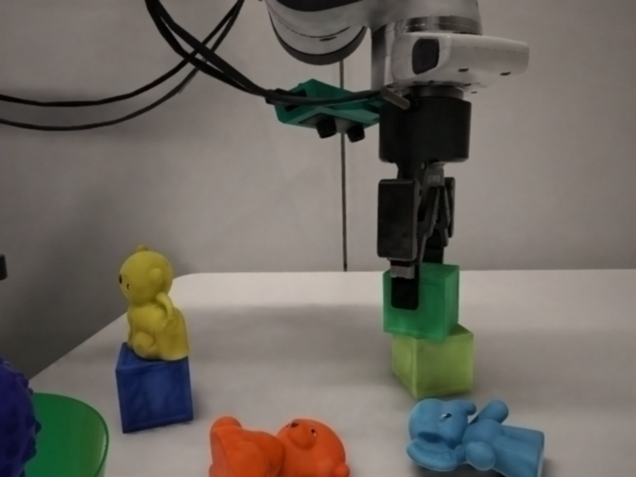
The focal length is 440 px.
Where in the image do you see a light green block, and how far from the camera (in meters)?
(430, 358), 0.378 meters

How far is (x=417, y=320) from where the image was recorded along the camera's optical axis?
0.374 meters

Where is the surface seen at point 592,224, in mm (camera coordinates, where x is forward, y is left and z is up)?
(800, -495, 25)

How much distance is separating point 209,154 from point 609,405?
2.282 ft

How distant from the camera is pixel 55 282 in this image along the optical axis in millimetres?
877

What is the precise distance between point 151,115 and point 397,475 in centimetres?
73.6

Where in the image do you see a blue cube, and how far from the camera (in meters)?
[137,378], 0.339 meters

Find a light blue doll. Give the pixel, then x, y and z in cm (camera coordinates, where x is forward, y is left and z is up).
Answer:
[523, 447], at (27.4, -12.7, -12.9)

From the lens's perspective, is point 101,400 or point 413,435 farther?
point 101,400

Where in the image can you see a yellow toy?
[155,307]

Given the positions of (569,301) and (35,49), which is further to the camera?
(35,49)

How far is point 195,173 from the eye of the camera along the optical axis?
824 mm

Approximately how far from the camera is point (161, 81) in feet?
1.567

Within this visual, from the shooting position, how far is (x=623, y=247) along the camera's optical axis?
80.4cm

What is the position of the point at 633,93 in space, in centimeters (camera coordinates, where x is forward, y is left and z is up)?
(75.9, -54.1, 24.7)

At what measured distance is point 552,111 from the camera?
771 millimetres

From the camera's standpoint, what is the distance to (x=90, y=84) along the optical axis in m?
0.807

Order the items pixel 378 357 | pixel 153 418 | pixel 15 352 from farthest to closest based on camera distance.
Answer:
pixel 15 352
pixel 378 357
pixel 153 418

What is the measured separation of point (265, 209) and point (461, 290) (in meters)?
0.375

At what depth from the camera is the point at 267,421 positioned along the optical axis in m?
0.355

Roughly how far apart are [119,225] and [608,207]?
902 mm
